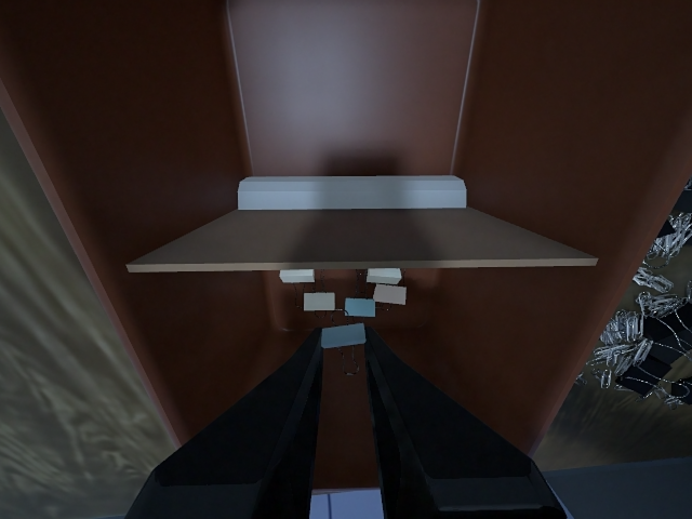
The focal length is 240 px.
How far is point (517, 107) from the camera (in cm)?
9.0
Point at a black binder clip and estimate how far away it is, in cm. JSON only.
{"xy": [636, 375], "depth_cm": 19.9}
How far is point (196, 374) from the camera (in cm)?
9.2
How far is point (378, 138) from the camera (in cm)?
12.4
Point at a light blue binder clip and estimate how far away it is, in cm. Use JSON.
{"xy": [329, 335], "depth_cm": 10.8}
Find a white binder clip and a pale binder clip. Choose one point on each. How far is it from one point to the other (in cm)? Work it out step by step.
White binder clip: pixel (318, 302), depth ≈ 16.0 cm
Pale binder clip: pixel (387, 291), depth ≈ 15.9 cm
Gap in the image plane ≈ 4.6 cm
Depth gap = 16.0 - 15.9 = 0.1 cm
Straight-line distance = √(gap in the image plane² + depth gap²) = √(4.6² + 0.1²) = 4.6 cm
